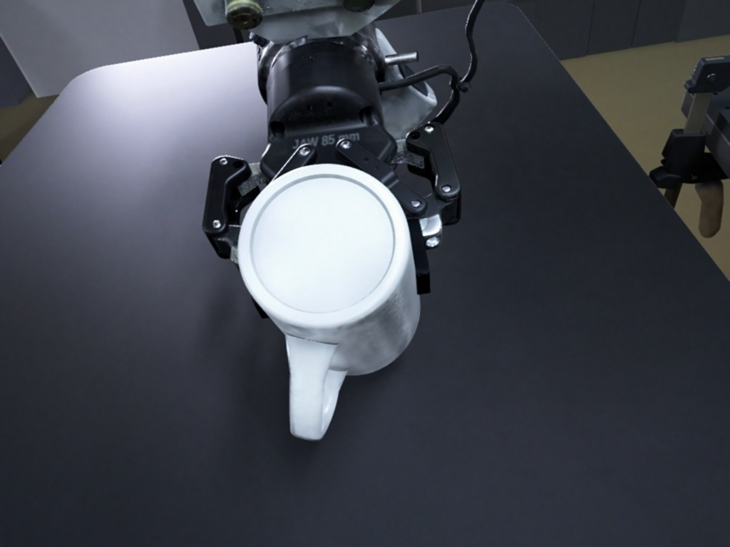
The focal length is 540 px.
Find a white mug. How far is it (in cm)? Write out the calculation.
Position in the image: (321, 223)
Opposite edges: (269, 316), (415, 271)
Size in the image = √((415 − 269)² + (316 − 271)²) = 153 px
True size ≈ 6.6 cm
Distance = focal length × true size / size in the image = 540 × 6.6 / 153 = 23.3 cm
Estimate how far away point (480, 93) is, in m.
0.609
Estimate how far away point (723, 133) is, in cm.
51.7
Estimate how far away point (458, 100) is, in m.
0.396
